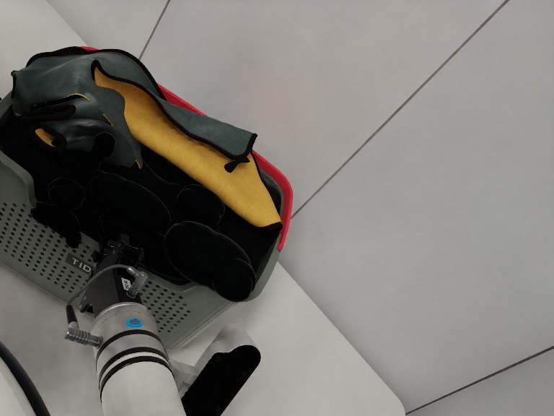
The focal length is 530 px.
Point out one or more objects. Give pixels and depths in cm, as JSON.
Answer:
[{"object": "grey-blue cloth", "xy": [63, 81], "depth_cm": 59.5}]

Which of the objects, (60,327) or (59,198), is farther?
(60,327)

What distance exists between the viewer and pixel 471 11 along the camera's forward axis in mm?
667

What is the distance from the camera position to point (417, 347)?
910 mm

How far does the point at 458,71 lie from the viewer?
27.63 inches

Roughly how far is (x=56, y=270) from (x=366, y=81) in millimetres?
493

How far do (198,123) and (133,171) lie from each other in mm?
110

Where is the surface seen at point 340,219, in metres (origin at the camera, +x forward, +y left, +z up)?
(0.888, -0.106, -0.020)

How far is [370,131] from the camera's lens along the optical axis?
0.799 meters

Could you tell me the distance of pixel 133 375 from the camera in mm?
401

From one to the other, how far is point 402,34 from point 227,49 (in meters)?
0.297

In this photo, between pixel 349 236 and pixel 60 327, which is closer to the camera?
pixel 60 327

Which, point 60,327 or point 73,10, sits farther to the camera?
point 73,10

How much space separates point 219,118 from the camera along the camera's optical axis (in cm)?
94.1

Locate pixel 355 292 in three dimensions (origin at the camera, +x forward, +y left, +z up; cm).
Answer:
(93.0, -13.6, -14.6)

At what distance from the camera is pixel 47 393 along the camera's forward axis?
2.098 ft

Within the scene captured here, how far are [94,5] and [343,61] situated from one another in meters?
0.510

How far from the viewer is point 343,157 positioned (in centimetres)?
84.1
